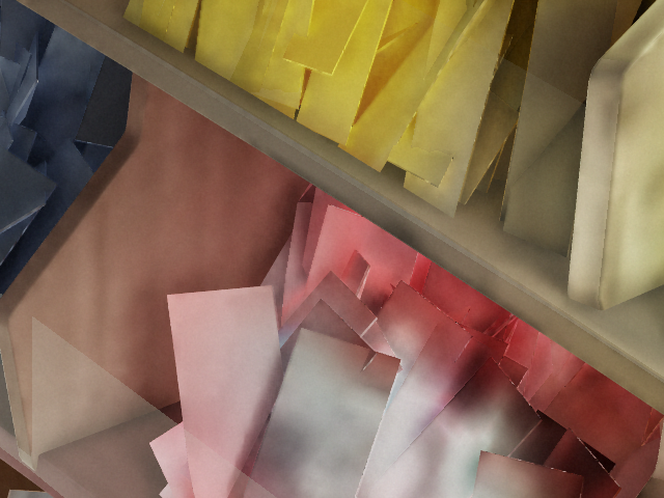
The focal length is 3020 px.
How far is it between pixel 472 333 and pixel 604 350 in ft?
0.517

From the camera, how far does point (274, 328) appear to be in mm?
723

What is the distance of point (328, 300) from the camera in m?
0.738

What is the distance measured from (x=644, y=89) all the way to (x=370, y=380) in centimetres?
17.0

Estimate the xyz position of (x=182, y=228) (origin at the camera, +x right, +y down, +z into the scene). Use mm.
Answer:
(-37, -5, 749)

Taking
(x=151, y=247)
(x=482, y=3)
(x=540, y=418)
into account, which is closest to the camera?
(x=482, y=3)

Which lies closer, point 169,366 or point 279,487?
point 279,487

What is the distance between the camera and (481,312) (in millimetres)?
736

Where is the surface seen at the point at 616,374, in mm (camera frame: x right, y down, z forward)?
(54, 24, 571)

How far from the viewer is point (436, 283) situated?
74.2 cm

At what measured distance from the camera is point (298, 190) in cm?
77.2

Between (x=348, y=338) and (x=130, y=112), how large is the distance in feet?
0.250

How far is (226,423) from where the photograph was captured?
721 mm

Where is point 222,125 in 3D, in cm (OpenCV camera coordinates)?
(-2.3, -2.6, 64.3)

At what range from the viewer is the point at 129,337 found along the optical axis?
0.755m

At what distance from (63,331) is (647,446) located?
145mm

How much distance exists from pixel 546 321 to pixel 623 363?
0.068 feet

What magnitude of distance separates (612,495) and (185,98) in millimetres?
130

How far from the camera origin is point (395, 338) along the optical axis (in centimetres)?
73.4

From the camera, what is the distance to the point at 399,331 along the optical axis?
2.408 ft

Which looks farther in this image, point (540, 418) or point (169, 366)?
point (169, 366)

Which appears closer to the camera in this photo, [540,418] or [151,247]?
[540,418]

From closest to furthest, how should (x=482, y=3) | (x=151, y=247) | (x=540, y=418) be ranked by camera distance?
(x=482, y=3) → (x=540, y=418) → (x=151, y=247)
